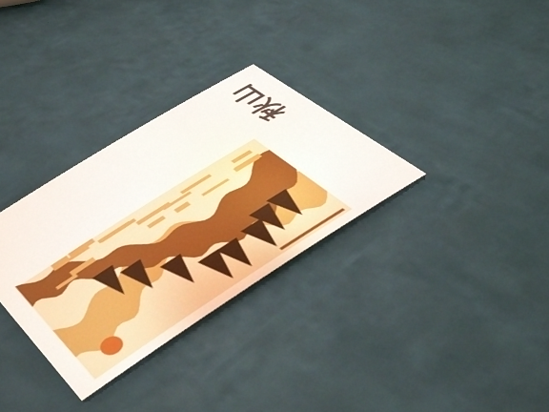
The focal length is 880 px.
> For this image, determine the depth of point (428, 299). (Unit: inches) Just the number.
11.0
> In this image, which is closer: point (476, 297) or point (108, 55)?
point (476, 297)
> depth from camera for the white picture card at (78, 265)
(Unit: inches) Just the number.
11.5
